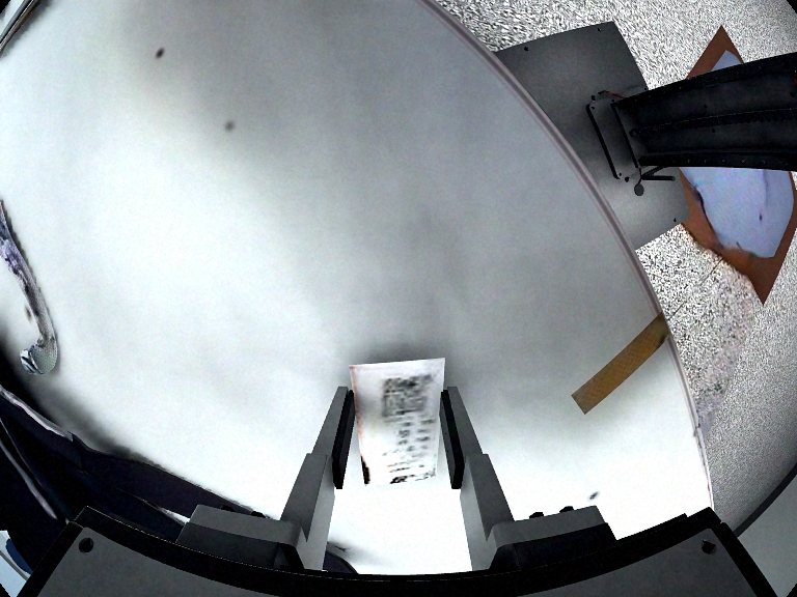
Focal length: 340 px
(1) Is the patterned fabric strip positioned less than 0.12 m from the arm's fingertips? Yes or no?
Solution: no
